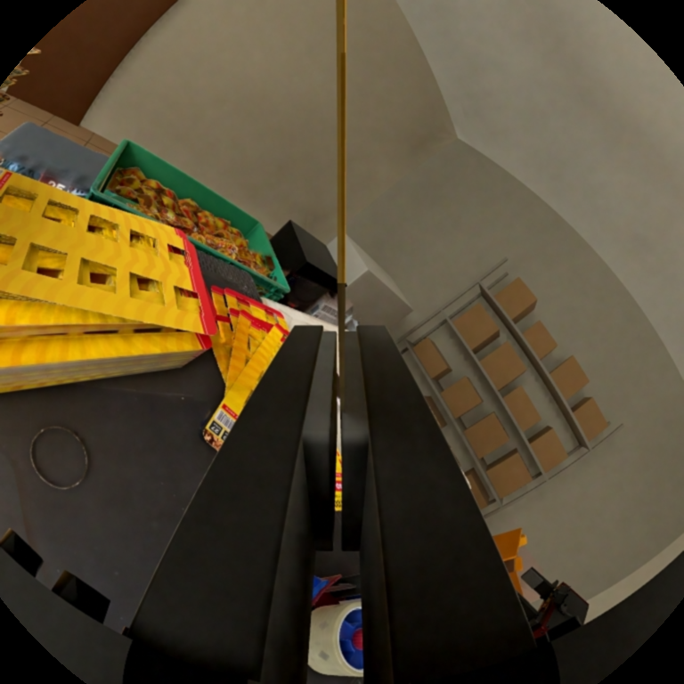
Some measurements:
Input: How far back is the loose snack bags located at (133, 179) relative to the card wad located at (126, 363), as seen by the camera (mm)?
Output: About 334 mm
Input: Compute the depth of the spot at (85, 264) in camera coordinates. In mm, please.
Output: About 191 mm
Input: Could you figure out which of the spot at (225, 223) and the fanned yellow cards located at (237, 367) is farther away?
Output: The spot at (225, 223)
Input: Which is nearer in depth, the spot at (89, 264) or the spot at (330, 587)?
Output: The spot at (89, 264)
Input: distance from camera to the spot at (218, 212) (mm)?
Output: About 889 mm
